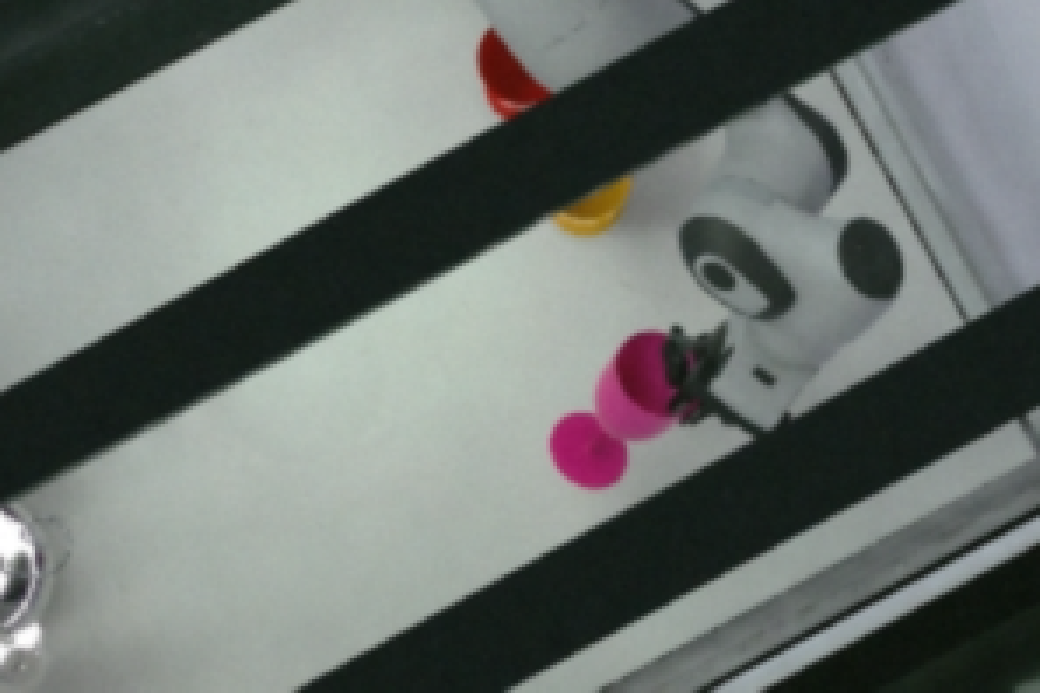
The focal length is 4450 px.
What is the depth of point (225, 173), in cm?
417.9
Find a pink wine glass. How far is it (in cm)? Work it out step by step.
Position in the image: (604, 453)
Edge pixels: (595, 383), (651, 438)
Size in the image = √((651 − 595)² + (438 − 383)²) = 78 px
Real size ≈ 6.9 cm
Depth = focal length × real size / size in the image = 4450 × 6.9 / 78 = 393.7 cm
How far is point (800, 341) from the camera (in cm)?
368.2
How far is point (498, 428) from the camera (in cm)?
415.3
